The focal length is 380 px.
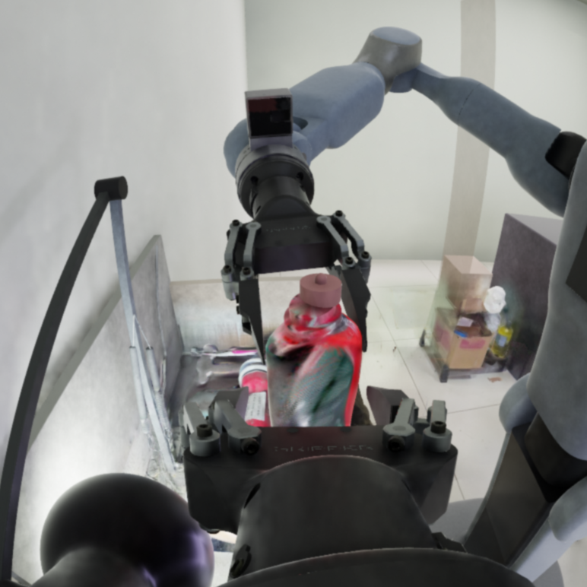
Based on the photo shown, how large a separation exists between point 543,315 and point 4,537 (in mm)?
1975

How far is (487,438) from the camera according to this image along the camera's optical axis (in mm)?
1463

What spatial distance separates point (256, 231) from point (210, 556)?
226 millimetres

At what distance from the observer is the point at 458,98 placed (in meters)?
0.494

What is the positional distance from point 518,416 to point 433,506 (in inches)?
21.36

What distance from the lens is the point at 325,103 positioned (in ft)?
1.371

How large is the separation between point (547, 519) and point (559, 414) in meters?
0.193

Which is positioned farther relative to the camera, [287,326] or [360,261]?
[360,261]

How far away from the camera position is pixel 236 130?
393 mm

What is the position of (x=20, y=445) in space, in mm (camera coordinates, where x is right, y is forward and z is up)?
(-146, 151, -78)

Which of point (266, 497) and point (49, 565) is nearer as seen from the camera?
point (266, 497)

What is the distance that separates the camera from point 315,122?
0.416 m

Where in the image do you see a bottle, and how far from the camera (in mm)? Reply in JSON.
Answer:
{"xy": [325, 356], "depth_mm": 201}

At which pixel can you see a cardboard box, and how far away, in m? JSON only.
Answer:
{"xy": [468, 343], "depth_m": 1.662}

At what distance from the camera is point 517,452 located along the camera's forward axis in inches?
19.46

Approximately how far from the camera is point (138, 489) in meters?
0.196

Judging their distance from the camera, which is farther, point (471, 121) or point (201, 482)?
point (471, 121)

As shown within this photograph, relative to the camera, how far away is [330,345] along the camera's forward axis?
19.6cm

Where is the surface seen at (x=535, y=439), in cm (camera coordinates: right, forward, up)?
(36.6, 45.0, -20.9)
